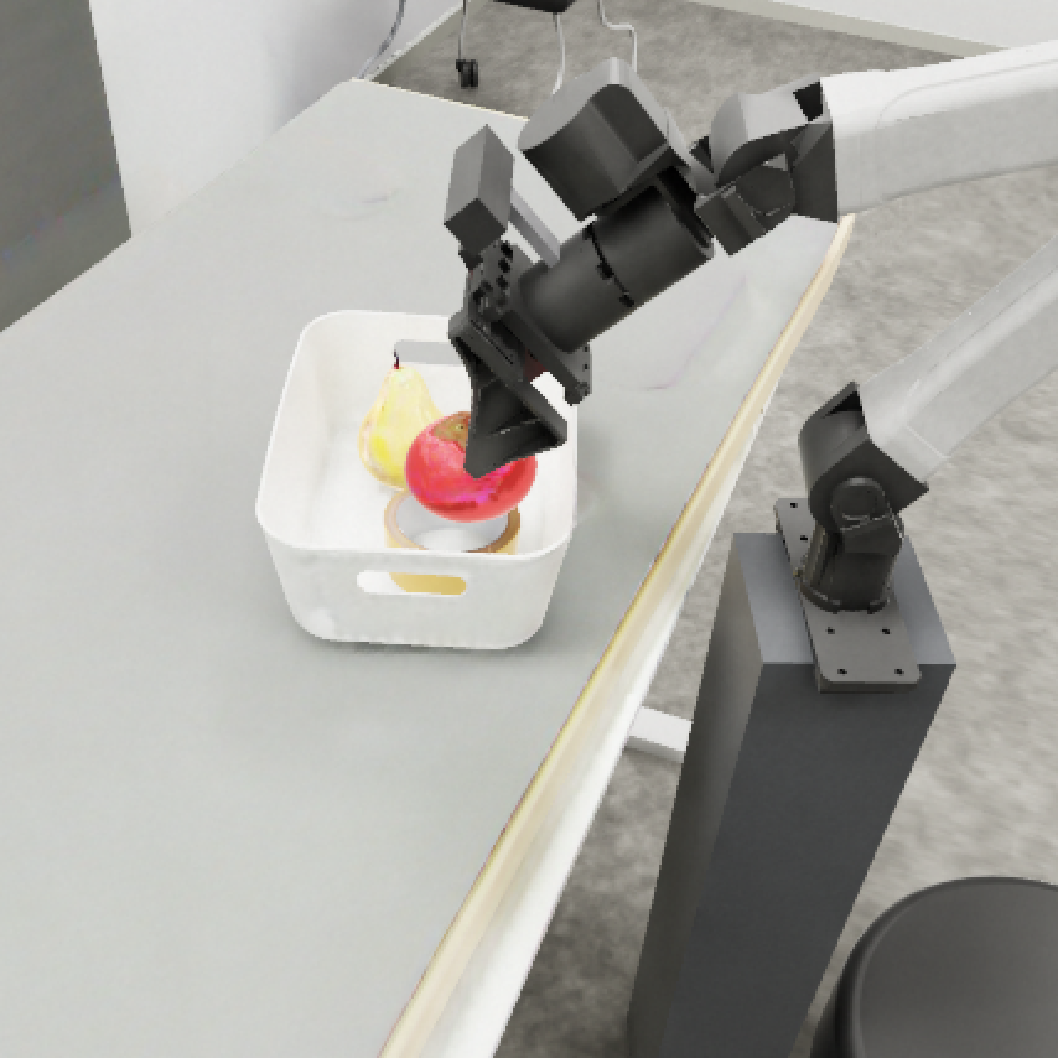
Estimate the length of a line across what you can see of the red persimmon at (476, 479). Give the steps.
True size ≈ 8.0 cm
Edge pixels: (414, 438), (515, 505)
Apparent size = √((515 - 414)² + (505 - 438)²) = 121 px
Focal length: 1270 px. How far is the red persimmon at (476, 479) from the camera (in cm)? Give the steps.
Distance from the camera = focal length × true size / apparent size = 1270 × 8.0 / 121 = 84.0 cm
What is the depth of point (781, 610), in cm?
92.7
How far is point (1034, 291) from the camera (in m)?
0.745
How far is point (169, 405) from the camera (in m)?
1.043
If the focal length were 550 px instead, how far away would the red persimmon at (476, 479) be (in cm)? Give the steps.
Distance from the camera = focal length × true size / apparent size = 550 × 8.0 / 121 = 36.4 cm
